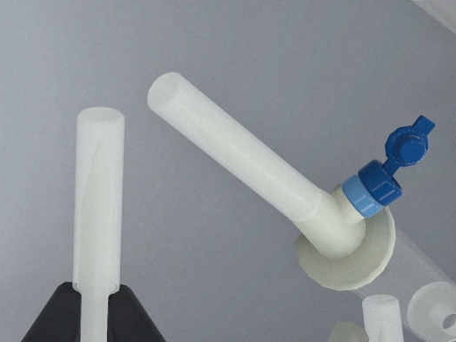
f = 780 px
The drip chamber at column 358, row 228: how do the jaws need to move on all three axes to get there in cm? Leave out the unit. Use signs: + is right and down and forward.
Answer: (4.4, -0.4, 1.6)
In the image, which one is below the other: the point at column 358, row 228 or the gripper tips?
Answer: the gripper tips
